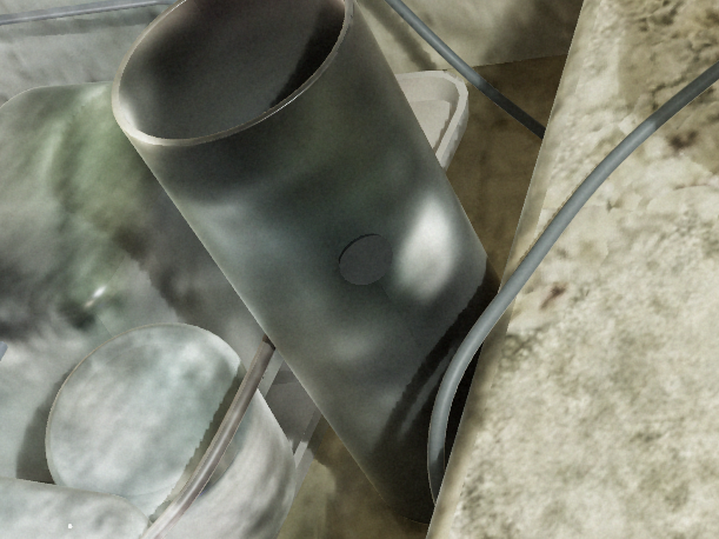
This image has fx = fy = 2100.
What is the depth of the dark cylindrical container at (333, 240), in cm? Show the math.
Real span ~ 8.1 cm
Edges: (244, 303), (441, 165)
Span in pixels = sqrt((441 - 244)**2 + (303 - 165)**2) = 241 px
Distance from the camera = focal length * real span / span in pixels = 2100 * 8.1 / 241 = 70.6 cm
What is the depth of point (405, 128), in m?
0.69
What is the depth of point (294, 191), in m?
0.66
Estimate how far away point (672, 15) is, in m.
0.77
